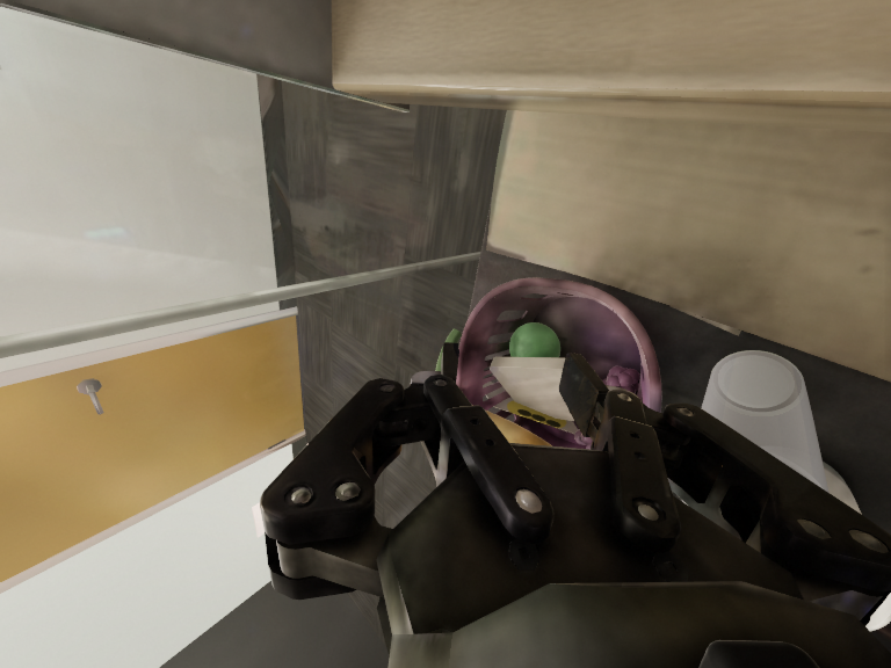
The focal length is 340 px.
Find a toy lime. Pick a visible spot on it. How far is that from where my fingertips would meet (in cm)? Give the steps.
Where the fingertips would meet: pixel (508, 362), depth ≈ 17.1 cm
Toy lime: pixel (543, 342), depth ≈ 30.6 cm
Ahead = object depth - fingertip depth = 30.6 - 17.1 = 13.5 cm
Right of the fingertips ≈ 5.7 cm
Down from the fingertips ≈ -0.6 cm
Total distance = √(ahead² + right² + down²) = √(13.5² + 5.7² + (-0.6)²) = 14.7 cm
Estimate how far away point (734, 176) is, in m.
0.23
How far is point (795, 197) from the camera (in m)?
0.21
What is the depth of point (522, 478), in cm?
7.6
